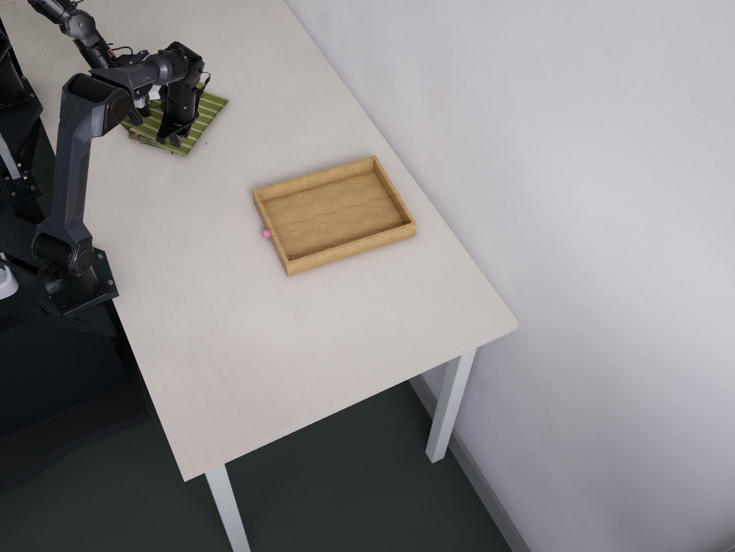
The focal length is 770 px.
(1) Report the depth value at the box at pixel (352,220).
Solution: Around 5.4 feet.
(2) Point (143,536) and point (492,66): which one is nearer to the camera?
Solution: Point (492,66).
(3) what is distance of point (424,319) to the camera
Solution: Around 5.0 feet.
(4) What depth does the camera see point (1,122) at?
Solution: Around 5.8 feet.
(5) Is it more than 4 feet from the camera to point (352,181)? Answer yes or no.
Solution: Yes.
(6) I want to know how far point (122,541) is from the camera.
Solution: Around 6.5 feet.
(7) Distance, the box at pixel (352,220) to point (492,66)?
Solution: Around 1.6 feet.
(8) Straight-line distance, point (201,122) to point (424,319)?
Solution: Around 2.4 feet.
